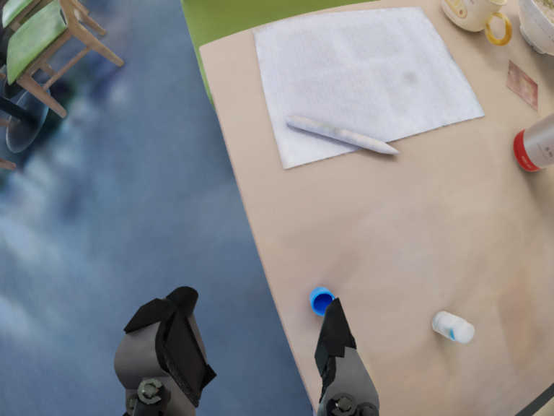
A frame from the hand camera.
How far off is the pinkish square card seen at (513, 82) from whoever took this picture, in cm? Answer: 31.4
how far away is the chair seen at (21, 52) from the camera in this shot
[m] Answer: 0.764
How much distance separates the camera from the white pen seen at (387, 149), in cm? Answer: 29.9
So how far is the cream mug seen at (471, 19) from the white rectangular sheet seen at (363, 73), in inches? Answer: 9.0
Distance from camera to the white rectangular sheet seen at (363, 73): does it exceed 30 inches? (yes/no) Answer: No
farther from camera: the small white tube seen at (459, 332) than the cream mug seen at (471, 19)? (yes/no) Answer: No
